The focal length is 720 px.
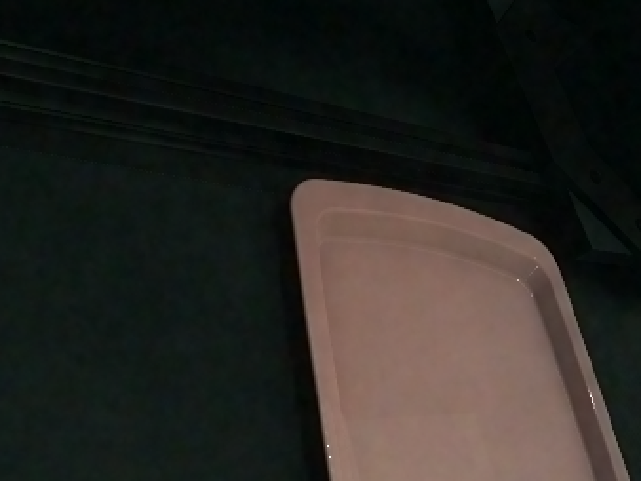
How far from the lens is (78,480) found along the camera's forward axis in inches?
7.08

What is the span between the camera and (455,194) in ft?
1.129

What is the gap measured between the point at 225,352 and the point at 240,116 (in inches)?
3.38

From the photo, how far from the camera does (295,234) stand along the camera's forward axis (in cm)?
25.2

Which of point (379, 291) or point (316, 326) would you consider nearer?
point (316, 326)

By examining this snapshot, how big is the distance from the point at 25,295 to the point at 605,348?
10.72 inches

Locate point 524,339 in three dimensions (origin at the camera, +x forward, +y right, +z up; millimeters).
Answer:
(312, 87, -43)

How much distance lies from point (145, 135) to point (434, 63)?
7.88 inches

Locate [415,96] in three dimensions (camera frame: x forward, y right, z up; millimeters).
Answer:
(371, 47, 72)

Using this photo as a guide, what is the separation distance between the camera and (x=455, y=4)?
1.467ft

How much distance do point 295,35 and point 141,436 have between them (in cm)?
21.0

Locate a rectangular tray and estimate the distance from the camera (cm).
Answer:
(478, 421), 27.0 cm

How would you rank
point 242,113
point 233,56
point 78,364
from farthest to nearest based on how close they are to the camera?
1. point 233,56
2. point 242,113
3. point 78,364

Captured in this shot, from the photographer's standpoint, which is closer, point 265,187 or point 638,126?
point 265,187

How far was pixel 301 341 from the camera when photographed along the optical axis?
0.246 metres

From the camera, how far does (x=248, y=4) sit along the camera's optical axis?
33.0 cm

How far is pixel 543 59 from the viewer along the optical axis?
40.2cm

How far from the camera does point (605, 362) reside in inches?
13.62
